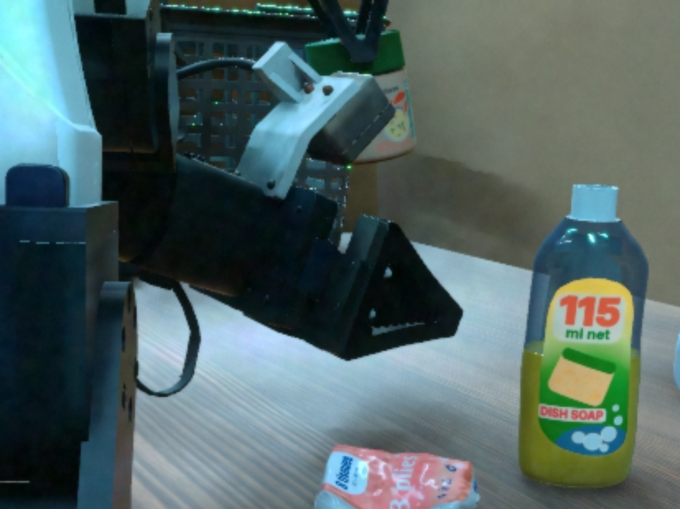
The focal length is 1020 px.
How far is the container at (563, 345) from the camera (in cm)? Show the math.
Actual size ~ 15.8 cm
Opposite edges: (571, 487), (595, 184)
Apparent size = sqrt((595 - 571)**2 + (487 - 184)**2) = 304 px
Depth = focal length * actual size / apparent size = 1020 * 15.8 / 304 = 53.0 cm
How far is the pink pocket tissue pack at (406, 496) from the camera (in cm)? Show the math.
Actual size ~ 7.2 cm
Opposite edges: (319, 488), (477, 504)
Apparent size = sqrt((477 - 319)**2 + (504 - 488)**2) = 159 px
Depth = focal length * actual size / apparent size = 1020 * 7.2 / 159 = 46.2 cm
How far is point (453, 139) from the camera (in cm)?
132.2
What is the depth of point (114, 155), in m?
0.416
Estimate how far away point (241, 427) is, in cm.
61.0
